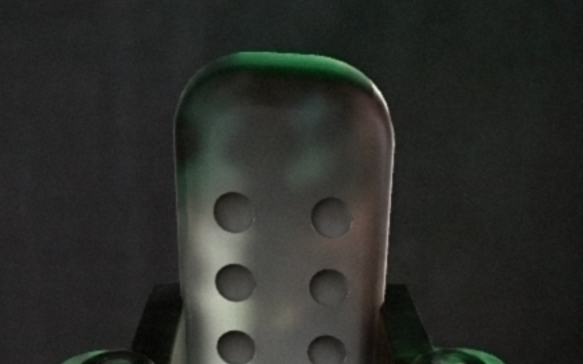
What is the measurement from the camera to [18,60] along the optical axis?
0.294 m

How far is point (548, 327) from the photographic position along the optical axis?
0.354 meters

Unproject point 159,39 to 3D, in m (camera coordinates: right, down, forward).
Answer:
(-0.043, -0.046, 0.299)

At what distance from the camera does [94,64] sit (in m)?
0.298

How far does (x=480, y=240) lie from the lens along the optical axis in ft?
1.110

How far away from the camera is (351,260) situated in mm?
162

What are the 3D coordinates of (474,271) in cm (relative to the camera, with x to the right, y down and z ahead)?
(6.7, 3.3, 34.2)

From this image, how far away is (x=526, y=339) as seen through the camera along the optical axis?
354 mm

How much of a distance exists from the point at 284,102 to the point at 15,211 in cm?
18.5

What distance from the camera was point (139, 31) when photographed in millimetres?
298

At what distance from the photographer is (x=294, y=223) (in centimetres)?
15.9

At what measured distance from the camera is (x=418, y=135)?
0.323 m

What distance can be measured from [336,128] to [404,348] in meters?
0.038

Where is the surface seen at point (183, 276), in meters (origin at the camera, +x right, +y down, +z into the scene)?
(-0.019, 0.017, 0.165)

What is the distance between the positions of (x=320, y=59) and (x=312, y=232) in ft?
0.097

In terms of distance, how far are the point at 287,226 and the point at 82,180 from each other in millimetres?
165

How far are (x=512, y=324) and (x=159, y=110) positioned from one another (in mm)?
156
